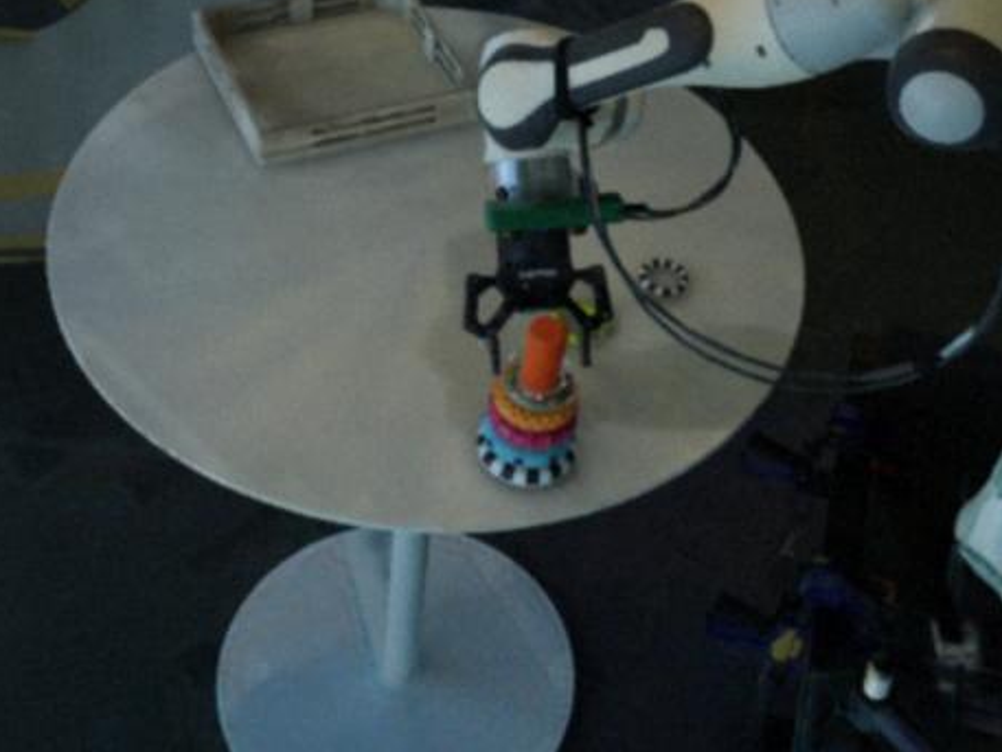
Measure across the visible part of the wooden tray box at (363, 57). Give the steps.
Actual size: about 31.0 cm
Endpoints: (219, 89), (446, 39)
Apparent size = sqrt((446 - 219)^2 + (89 - 39)^2) = 232 px
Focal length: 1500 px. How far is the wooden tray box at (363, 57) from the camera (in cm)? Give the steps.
Depth = focal length * actual size / apparent size = 1500 * 31.0 / 232 = 200.4 cm
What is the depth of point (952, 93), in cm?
118.0
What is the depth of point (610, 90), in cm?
133.6
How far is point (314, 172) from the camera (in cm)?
189.3
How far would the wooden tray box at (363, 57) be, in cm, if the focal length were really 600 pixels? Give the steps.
Depth = focal length * actual size / apparent size = 600 * 31.0 / 232 = 80.2 cm
